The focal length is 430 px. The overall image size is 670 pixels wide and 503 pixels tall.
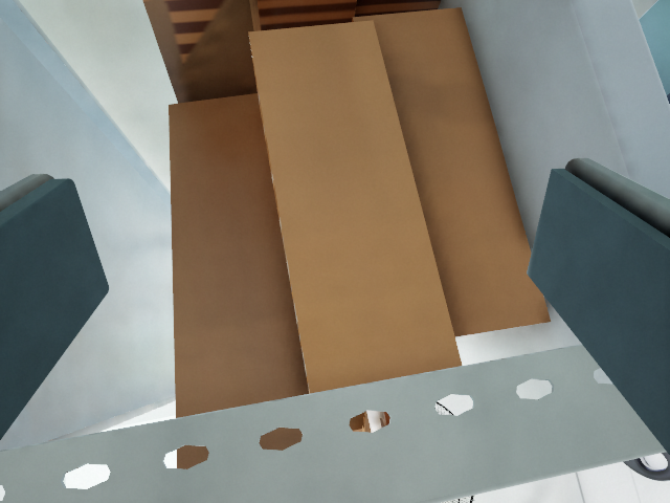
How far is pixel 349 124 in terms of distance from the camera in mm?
206

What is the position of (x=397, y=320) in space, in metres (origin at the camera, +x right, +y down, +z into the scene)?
(0.026, 0.029, 0.181)

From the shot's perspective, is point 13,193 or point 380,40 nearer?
point 13,193

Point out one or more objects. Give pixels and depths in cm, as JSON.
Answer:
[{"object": "brown cardboard box", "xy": [345, 260], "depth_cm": 18.7}]

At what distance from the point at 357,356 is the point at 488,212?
0.108 metres

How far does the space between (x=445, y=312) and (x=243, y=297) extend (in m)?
0.096

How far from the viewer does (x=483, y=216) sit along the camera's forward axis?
0.738 ft

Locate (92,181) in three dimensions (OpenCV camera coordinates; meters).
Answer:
(-0.315, -0.090, 0.561)

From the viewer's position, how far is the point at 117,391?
1.756 feet

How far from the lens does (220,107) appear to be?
0.904 feet

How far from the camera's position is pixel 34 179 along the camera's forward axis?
0.214 ft

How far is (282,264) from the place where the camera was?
0.222 metres

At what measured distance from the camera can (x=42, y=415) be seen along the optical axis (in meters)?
0.376

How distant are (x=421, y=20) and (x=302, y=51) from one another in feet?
0.274

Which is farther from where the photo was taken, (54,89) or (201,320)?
(54,89)

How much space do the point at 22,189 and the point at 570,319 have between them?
8.3 cm

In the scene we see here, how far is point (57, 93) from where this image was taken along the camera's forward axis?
50.0cm

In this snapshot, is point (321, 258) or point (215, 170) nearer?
point (321, 258)
